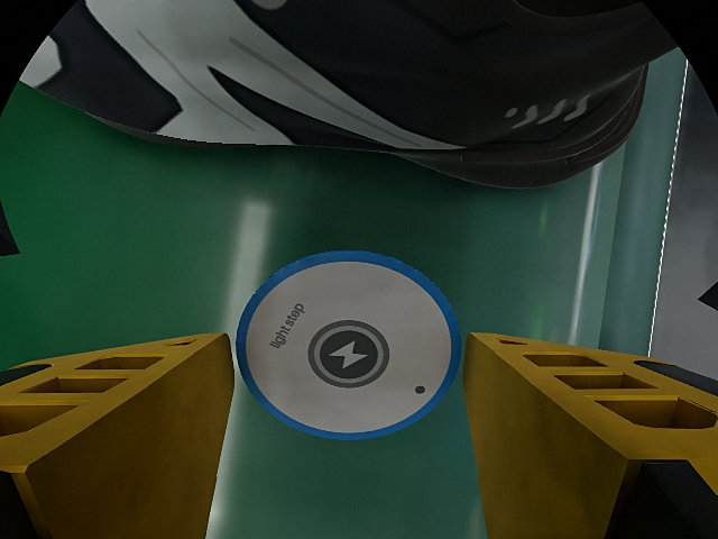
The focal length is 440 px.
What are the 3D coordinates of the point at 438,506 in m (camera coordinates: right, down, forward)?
(0.030, 0.089, 0.166)

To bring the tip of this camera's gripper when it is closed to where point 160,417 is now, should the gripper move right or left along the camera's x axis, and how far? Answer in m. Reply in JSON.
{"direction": "left", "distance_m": 0.025}

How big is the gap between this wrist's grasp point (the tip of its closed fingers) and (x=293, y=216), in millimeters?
75

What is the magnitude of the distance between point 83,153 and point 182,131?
0.157 feet

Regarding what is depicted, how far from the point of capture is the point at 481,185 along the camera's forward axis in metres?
0.17

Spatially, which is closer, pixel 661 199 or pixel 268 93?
pixel 268 93

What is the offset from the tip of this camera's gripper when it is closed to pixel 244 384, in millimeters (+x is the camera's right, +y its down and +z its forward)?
(-39, 23, 58)

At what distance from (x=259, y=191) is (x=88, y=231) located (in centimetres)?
6.0

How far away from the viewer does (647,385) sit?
5.8 cm

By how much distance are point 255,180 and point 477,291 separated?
0.304 feet

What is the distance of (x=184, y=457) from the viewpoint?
71 millimetres

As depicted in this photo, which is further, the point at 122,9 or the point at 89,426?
the point at 122,9

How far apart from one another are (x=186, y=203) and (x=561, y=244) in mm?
142

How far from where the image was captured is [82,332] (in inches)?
5.94

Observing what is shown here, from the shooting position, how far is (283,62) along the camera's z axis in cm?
10.2

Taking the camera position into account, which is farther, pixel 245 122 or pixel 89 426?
pixel 245 122

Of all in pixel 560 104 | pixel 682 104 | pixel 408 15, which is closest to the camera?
pixel 408 15

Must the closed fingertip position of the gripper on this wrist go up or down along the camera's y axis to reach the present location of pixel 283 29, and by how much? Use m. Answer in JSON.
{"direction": "up", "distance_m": 0.067}

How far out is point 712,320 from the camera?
155 millimetres

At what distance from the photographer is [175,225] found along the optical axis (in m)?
0.16

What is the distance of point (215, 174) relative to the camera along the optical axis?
15.8cm

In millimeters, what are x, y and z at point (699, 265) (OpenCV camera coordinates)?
(119, -1, 155)

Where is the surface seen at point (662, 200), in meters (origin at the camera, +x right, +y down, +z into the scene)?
(0.107, -0.024, 0.156)

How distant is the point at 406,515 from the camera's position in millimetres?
165

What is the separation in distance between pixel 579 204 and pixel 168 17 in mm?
154

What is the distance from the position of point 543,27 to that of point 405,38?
31 millimetres

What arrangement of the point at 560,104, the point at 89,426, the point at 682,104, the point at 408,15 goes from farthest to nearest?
the point at 682,104 → the point at 560,104 → the point at 408,15 → the point at 89,426
